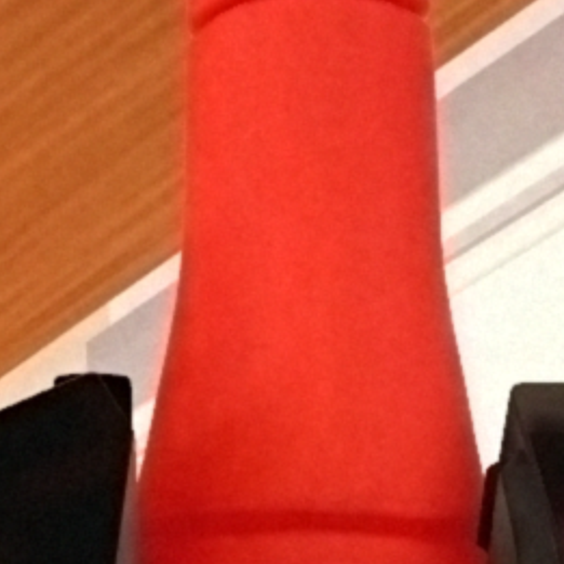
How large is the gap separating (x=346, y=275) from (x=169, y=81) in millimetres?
143

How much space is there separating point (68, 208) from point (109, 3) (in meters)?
0.043

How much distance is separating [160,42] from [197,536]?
14.8cm

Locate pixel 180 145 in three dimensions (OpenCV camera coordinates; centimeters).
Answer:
(-1.6, -2.2, 24.9)

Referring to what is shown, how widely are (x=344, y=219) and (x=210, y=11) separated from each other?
2.0 centimetres

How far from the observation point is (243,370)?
9.9 cm

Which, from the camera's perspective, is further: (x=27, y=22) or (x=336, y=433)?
(x=27, y=22)

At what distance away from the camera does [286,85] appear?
105 millimetres

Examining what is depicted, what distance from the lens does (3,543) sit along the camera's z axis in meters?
0.077

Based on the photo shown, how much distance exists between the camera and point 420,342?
10.0 centimetres

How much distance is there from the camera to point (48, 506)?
0.263 feet

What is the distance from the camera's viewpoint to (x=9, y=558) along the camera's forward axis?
0.250ft

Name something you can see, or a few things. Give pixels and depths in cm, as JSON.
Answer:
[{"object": "red handled fork", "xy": [366, 474], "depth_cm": 9.4}]

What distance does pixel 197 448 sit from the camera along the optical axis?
0.098 meters

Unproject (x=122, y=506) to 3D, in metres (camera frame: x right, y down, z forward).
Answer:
(-0.008, 0.012, 0.081)

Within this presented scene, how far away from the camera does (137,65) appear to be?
23.5 centimetres
